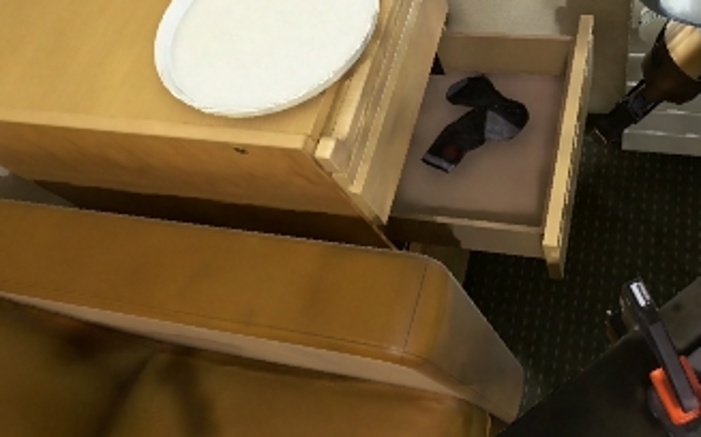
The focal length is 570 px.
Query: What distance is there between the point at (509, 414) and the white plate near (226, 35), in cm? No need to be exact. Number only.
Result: 72
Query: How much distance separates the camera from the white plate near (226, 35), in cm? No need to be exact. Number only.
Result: 71
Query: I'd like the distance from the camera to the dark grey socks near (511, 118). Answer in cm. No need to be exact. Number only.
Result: 86
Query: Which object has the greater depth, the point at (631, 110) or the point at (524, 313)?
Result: point at (524, 313)
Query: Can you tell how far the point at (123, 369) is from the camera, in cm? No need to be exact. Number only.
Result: 90
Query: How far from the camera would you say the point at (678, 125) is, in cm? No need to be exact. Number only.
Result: 91
